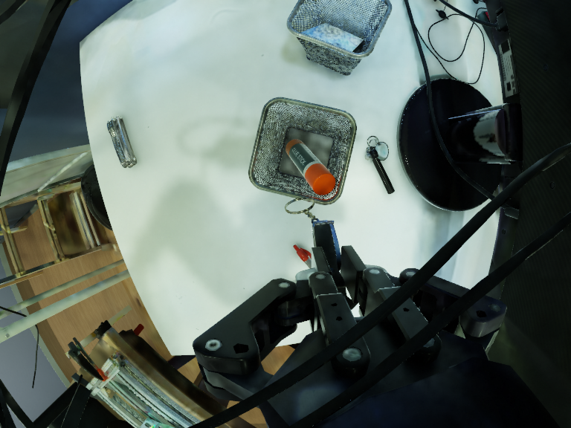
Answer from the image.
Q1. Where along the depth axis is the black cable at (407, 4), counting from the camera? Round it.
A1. 28 centimetres

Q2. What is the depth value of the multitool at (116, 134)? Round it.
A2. 36 centimetres

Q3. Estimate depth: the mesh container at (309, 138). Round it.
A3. 35 centimetres

